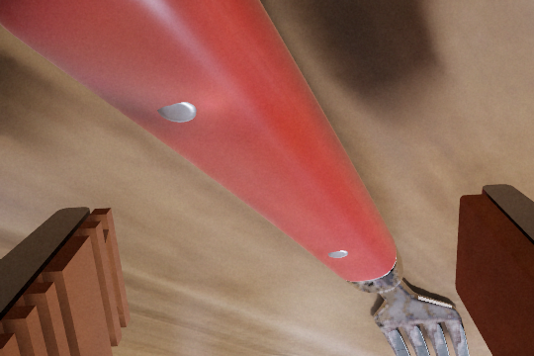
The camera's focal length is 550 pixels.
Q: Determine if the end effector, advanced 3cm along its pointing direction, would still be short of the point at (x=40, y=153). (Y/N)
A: N
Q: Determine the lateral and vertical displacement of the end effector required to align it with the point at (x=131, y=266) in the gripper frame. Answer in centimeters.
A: In the gripper's own frame, pointing the fingers straight at the point at (x=131, y=266) calls for a shift of 3.6cm to the left and 2.7cm down.
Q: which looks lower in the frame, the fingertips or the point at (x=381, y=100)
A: In the frame, the fingertips appear lower than the point at (x=381, y=100).
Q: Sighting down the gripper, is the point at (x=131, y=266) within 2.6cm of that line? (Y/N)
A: N
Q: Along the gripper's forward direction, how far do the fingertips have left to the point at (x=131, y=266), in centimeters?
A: 4.8cm.
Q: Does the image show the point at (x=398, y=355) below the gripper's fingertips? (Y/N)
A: Y.
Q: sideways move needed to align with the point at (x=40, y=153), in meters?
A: 0.038m to the left to line up with the point at (x=40, y=153).
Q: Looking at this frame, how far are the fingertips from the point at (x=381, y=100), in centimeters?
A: I'd put it at 2.5cm.
